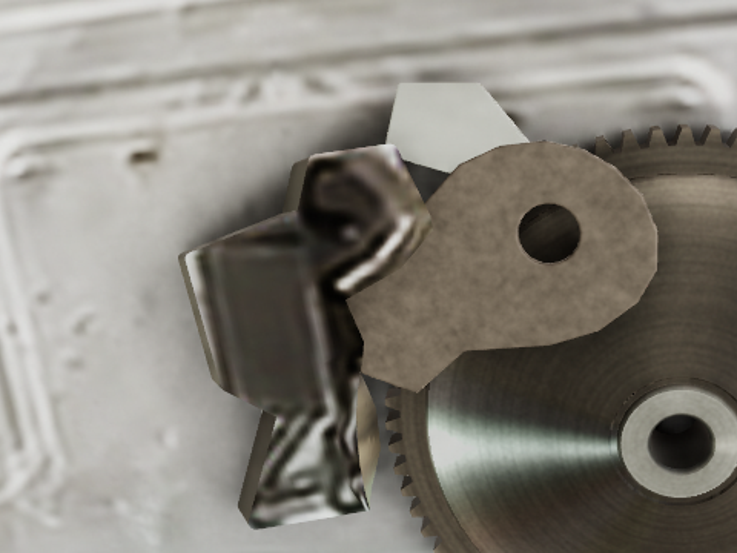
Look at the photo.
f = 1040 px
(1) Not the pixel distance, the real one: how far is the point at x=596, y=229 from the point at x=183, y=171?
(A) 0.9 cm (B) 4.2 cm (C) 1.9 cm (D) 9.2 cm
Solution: (D) 9.2 cm
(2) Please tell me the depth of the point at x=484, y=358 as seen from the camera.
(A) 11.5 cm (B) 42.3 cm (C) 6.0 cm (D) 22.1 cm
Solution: (D) 22.1 cm
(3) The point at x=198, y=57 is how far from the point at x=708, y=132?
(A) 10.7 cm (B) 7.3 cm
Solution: (A) 10.7 cm
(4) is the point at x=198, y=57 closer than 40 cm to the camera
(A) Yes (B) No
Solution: (A) Yes
